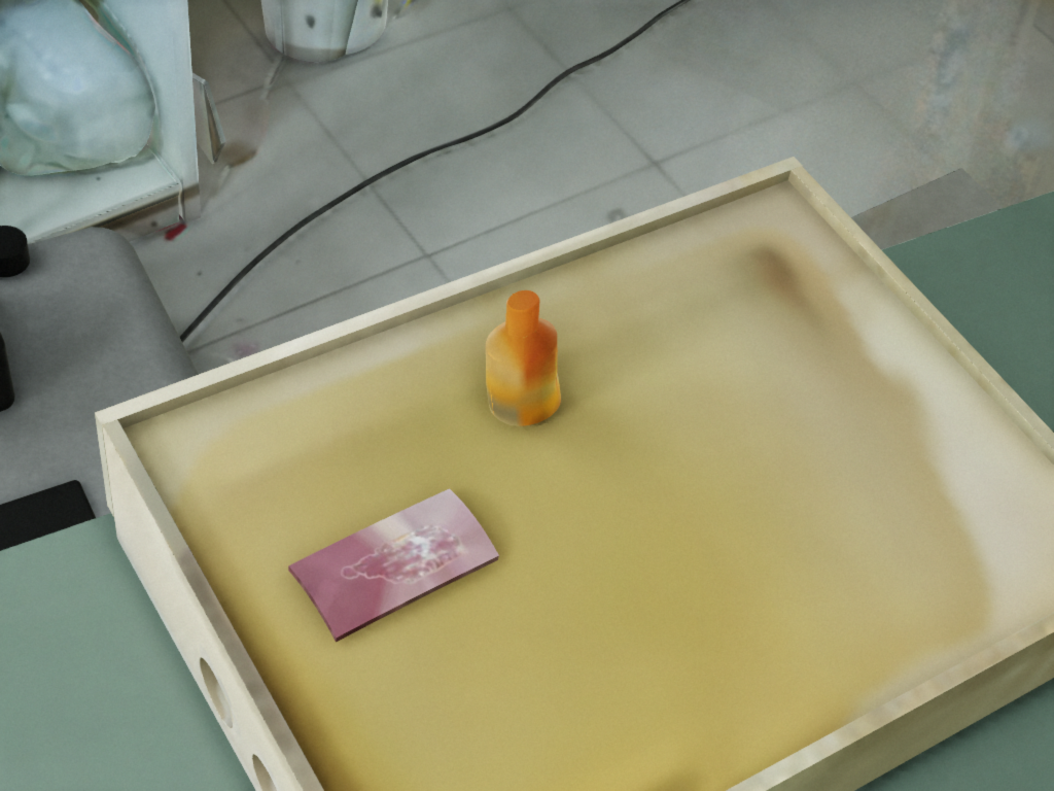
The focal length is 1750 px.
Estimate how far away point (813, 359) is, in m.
0.674
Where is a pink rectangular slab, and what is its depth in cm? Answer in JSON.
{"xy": [428, 548], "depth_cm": 59.4}
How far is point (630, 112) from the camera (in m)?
2.055
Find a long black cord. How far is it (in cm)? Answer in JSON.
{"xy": [285, 237], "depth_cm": 185.9}
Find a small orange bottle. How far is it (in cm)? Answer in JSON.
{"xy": [533, 364], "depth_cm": 60.8}
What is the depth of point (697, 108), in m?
2.073
